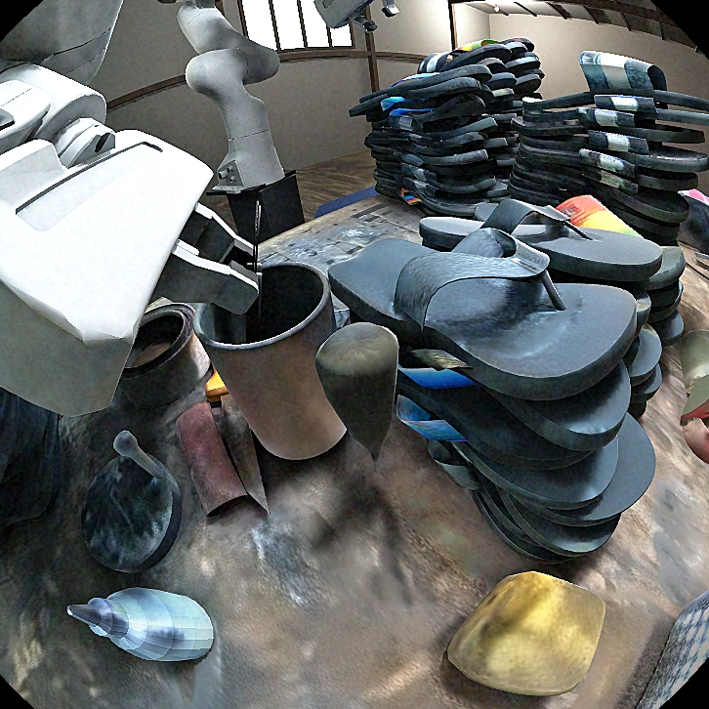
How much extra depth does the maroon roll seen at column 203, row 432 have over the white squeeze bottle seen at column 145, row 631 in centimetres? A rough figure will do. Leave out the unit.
13

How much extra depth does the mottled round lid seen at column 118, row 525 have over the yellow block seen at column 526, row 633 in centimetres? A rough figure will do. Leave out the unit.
7

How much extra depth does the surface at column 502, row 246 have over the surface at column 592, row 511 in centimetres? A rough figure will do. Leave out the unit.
4

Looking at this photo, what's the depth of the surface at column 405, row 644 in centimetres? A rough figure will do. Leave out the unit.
13

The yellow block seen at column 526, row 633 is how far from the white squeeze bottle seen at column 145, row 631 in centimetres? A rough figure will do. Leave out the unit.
18

